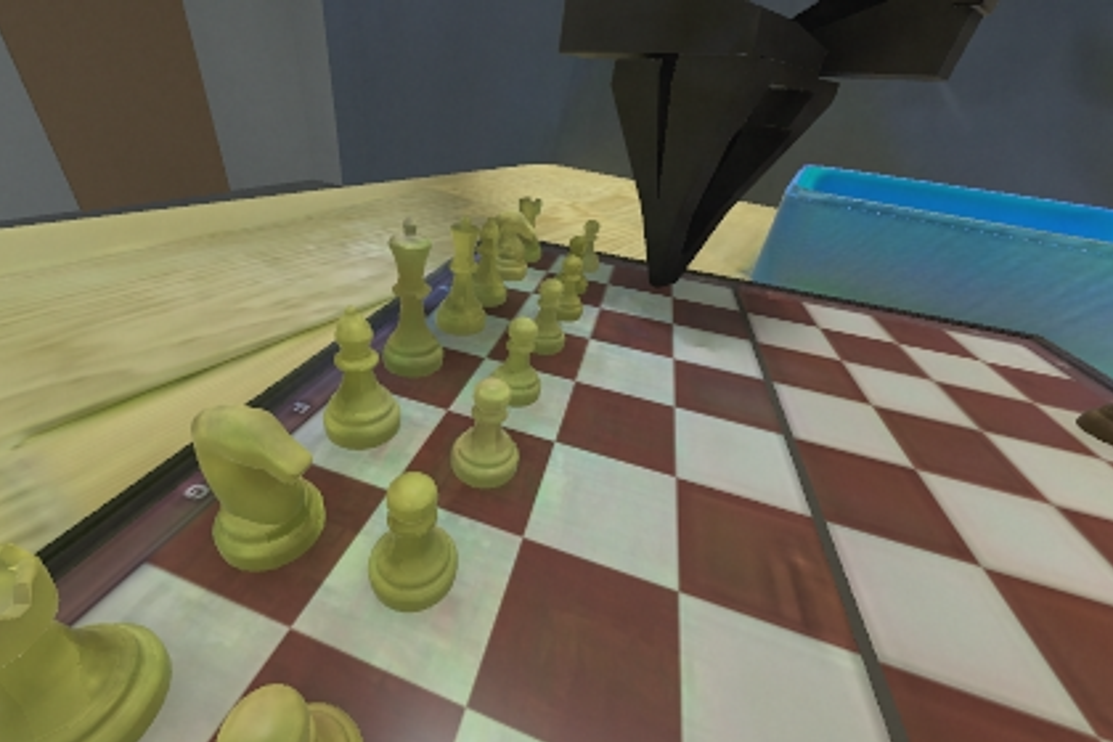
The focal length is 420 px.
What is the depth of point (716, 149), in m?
0.126
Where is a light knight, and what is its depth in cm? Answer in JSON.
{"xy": [258, 478], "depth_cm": 5.8}
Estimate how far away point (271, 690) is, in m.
0.035
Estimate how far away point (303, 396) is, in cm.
9.7
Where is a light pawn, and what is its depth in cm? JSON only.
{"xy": [406, 581], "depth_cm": 5.7}
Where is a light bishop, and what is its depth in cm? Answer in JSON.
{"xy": [359, 406], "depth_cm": 8.1}
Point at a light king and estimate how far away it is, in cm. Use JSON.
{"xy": [409, 337], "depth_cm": 10.3}
